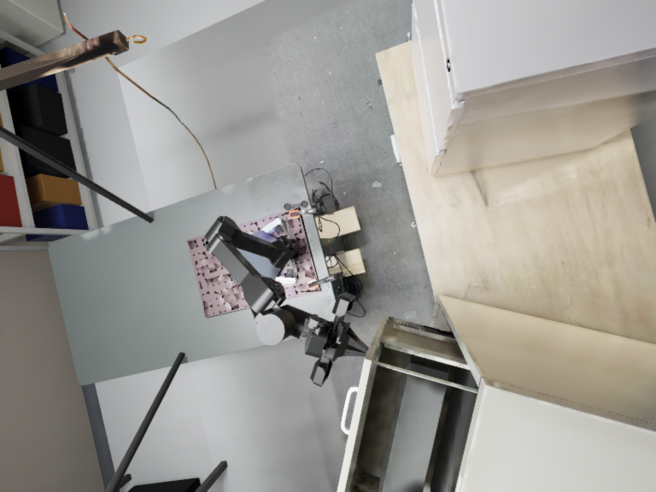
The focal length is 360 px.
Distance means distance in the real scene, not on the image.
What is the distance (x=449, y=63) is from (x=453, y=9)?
72 mm

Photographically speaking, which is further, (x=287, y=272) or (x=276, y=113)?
(x=276, y=113)

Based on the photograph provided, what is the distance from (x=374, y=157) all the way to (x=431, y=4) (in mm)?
1495

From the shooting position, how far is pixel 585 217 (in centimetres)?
106.7

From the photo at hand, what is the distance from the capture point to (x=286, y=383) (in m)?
2.216

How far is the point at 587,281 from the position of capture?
106.7 cm

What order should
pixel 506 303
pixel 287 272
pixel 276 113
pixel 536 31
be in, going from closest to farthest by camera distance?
pixel 536 31 < pixel 506 303 < pixel 287 272 < pixel 276 113

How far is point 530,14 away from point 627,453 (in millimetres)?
542

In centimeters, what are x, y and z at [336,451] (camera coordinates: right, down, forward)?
(5.4, 122.7, 214.7)

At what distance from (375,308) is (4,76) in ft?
5.880

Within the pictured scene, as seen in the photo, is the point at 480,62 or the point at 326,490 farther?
the point at 326,490

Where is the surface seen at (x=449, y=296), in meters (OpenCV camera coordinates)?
(0.391, 0.163, 1.155)

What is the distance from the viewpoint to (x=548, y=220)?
3.572 feet

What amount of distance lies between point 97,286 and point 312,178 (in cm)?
124.1

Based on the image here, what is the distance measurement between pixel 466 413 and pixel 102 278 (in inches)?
56.94

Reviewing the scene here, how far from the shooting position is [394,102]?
1.190 meters

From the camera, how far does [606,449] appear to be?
0.386 meters

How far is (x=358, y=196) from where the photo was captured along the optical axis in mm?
2109

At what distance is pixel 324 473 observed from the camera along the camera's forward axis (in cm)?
216.6

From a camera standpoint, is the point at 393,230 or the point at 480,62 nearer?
the point at 480,62

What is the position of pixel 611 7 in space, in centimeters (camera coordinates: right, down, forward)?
(36.3, -30.6, 46.1)

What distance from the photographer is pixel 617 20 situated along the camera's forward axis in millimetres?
459

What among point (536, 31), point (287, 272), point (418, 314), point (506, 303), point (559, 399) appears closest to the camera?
point (559, 399)
